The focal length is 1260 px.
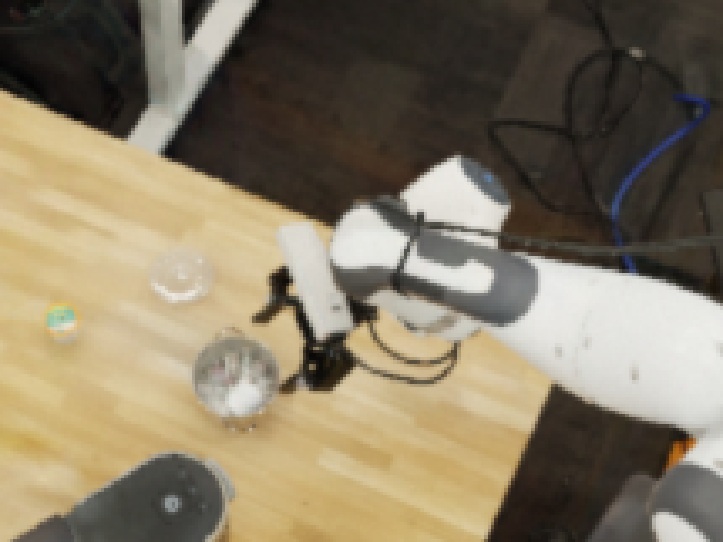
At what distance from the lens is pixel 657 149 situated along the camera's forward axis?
286.0 cm

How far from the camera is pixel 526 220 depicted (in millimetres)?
2758

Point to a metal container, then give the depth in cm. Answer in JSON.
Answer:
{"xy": [213, 395], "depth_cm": 171.8}

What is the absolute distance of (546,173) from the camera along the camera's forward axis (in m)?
2.819

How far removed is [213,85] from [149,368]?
4.170 ft

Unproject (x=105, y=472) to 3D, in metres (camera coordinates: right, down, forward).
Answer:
(-0.344, 0.271, 1.654)

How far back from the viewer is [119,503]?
1.321 m

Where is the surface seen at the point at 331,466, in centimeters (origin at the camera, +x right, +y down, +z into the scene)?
(-4.2, 26.3, 168.2)

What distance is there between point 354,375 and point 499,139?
122.7cm

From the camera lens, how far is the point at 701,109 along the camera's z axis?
2.928 m

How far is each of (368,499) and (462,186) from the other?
57.7 centimetres

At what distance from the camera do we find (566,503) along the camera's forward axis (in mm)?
2456

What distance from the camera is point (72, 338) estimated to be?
5.682 ft

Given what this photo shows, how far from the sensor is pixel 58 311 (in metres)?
1.717
